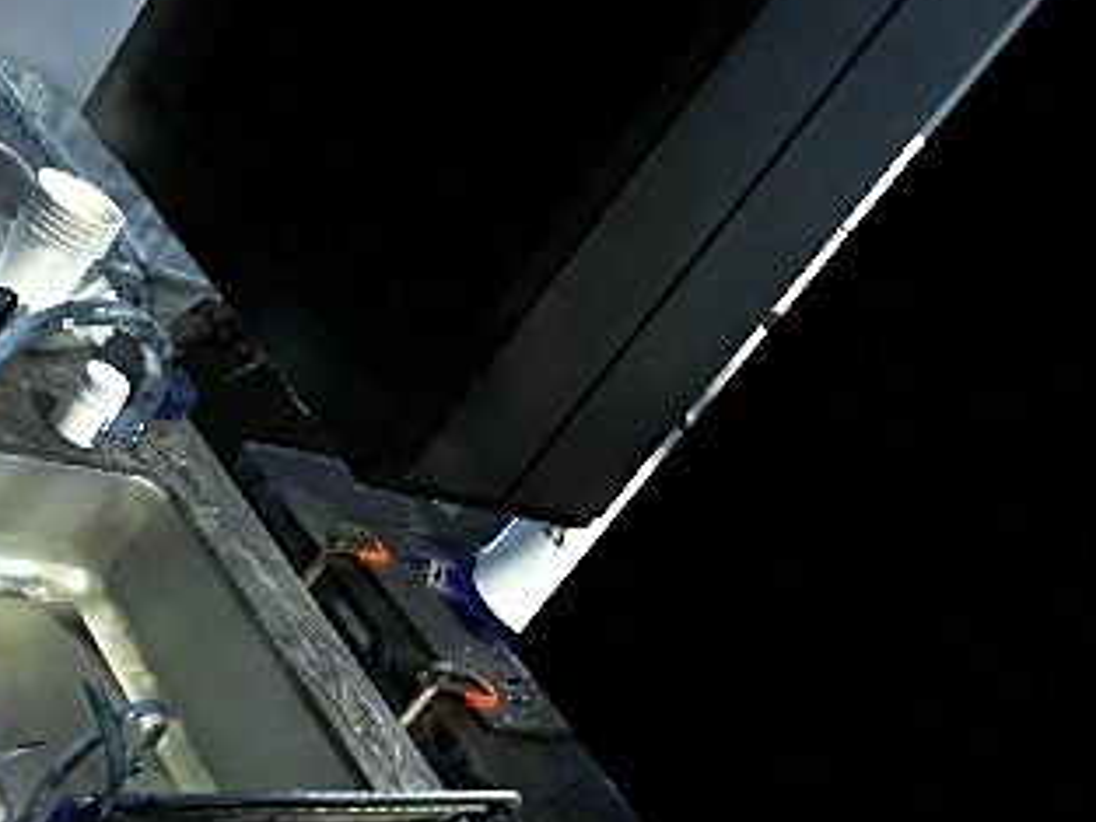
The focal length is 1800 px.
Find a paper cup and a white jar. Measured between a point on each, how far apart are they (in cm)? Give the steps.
Paper cup: pixel (85, 204), depth: about 169.3 cm
White jar: pixel (82, 414), depth: about 158.2 cm
Offset in the image plane: about 20.6 cm
Depth offset = 169.3 - 158.2 = 11.1 cm
Distance = sqrt(offset in the image plane^2 + depth offset^2) = sqrt(20.6^2 + 11.1^2) = 23.4 cm
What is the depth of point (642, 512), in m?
0.634
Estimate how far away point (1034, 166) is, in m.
0.553
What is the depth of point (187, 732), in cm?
160.1
